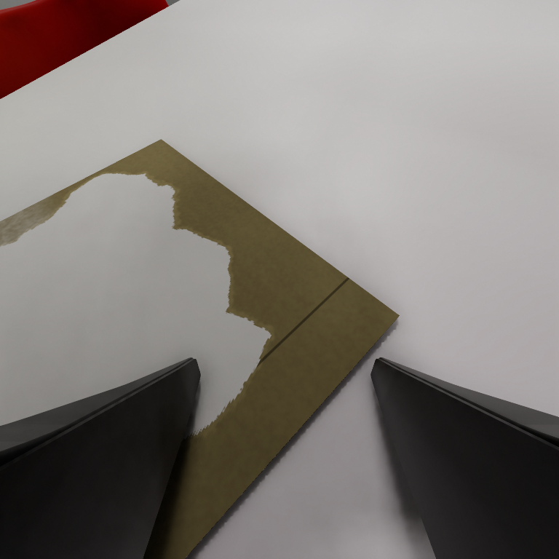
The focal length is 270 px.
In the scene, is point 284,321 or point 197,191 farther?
point 197,191

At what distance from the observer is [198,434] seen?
0.102m

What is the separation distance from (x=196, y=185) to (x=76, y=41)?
56.0cm

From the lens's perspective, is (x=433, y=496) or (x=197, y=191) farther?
(x=197, y=191)

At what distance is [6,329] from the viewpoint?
0.132m

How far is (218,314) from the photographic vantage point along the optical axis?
0.420ft

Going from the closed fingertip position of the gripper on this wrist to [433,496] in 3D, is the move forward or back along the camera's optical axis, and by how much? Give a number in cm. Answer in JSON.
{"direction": "back", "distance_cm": 3.9}

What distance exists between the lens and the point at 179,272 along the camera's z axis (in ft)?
0.468

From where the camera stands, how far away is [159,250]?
0.152 m

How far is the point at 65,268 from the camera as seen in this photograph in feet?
0.491

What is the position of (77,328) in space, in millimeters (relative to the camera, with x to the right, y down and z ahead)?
(-97, 24, 129)

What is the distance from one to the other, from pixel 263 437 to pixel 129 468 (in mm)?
50

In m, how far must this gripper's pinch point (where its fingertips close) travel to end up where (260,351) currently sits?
0.014

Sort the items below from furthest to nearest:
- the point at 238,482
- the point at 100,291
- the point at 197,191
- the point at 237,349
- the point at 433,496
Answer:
the point at 197,191 → the point at 100,291 → the point at 237,349 → the point at 238,482 → the point at 433,496

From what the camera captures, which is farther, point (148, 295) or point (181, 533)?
point (148, 295)

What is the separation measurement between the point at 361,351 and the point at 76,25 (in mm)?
720

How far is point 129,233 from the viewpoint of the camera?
161 millimetres

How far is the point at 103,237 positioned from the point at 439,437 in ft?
0.604

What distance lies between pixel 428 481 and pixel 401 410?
18 mm

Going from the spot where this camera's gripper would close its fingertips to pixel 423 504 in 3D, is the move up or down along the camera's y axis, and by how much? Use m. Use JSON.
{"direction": "down", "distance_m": 0.027}

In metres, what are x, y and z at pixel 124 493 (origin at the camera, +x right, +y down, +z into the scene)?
(-0.035, 0.048, 0.060)

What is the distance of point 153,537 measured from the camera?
0.087 metres

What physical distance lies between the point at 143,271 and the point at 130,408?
99 millimetres

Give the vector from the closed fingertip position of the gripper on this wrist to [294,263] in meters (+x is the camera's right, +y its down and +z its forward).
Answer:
(0.005, -0.043, 0.033)

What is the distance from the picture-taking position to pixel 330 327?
0.396 ft

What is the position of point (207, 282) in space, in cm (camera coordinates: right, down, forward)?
(-3.7, 0.1, 13.8)

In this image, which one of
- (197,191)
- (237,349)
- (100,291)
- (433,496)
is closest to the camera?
(433,496)
